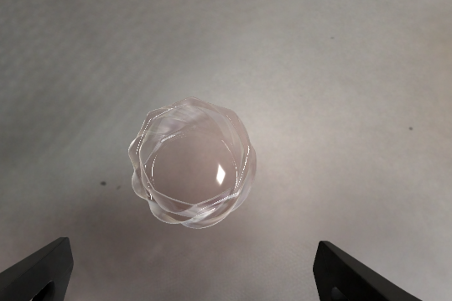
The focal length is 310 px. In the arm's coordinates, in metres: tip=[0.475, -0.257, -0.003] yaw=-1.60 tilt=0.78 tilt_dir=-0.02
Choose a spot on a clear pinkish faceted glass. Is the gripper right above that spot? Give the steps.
Clear pinkish faceted glass: pixel (202, 137)
Going straight down, the gripper lands at: (192, 252)
Gap right in the image ~ 0.005 m
Gap up in the image ~ 0.071 m
Image right, in the arm's axes = (cos(yaw), sin(yaw)) = (cos(-1.60), sin(-1.60)) = (-0.029, -1.000)
Image up, in the arm's axes = (-sin(yaw), cos(yaw)) = (1.000, -0.029)
Move = gap right * image right + gap up * image up = 0.005 * (-0.029, -1.000) + 0.071 * (1.000, -0.029) = (0.071, -0.007) m
Goal = tip + move = (0.475, -0.257) + (0.071, -0.007) = (0.546, -0.264) m
Distance to move = sqrt(0.071**2 + (-0.007)**2) = 0.071 m
Lined up (within 0.02 m)? 0.071 >= 0.02, so no
